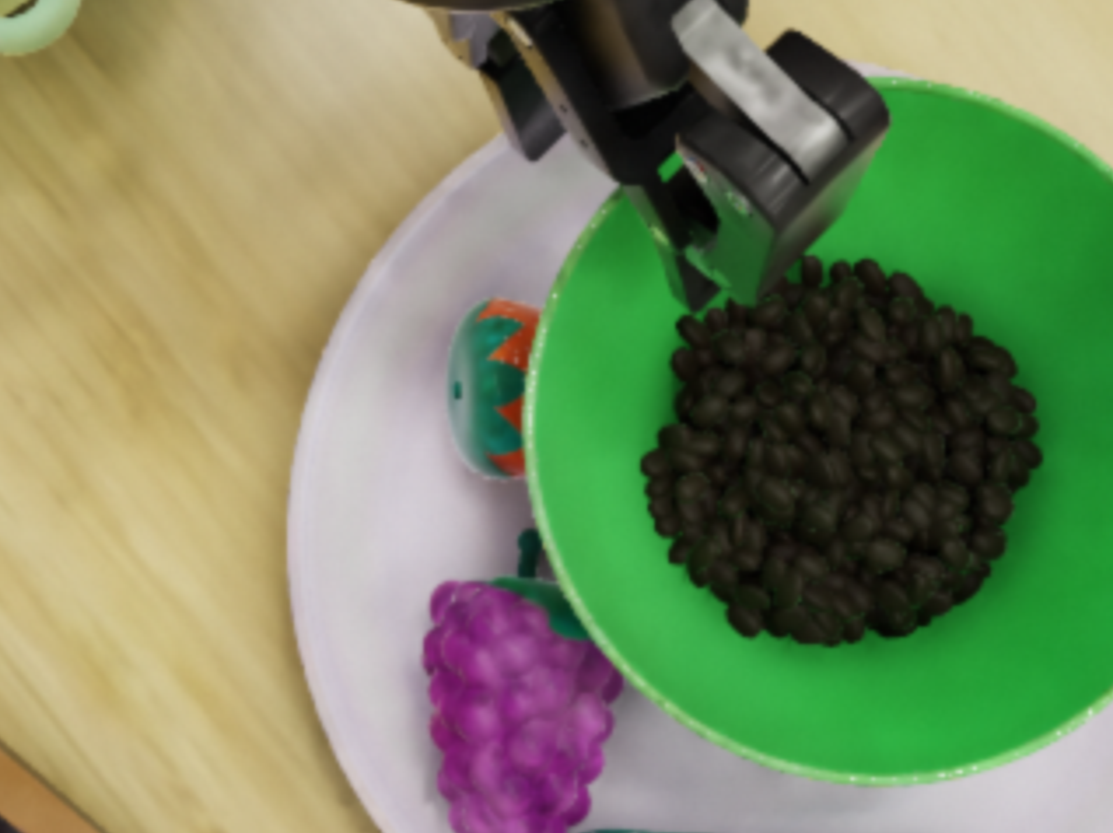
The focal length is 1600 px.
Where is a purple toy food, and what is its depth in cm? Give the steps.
Position in the image: (509, 652)
Edge pixels: (437, 584), (577, 822)
Apparent size = √((577 − 437)² + (822 − 584)²) = 276 px
Real size ≈ 6.8 cm
Distance = focal length × real size / apparent size = 1600 × 6.8 / 276 = 39.4 cm
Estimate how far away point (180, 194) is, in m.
0.422
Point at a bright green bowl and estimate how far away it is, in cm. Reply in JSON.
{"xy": [1069, 260], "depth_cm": 38.5}
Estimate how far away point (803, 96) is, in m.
0.255
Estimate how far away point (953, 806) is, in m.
0.423
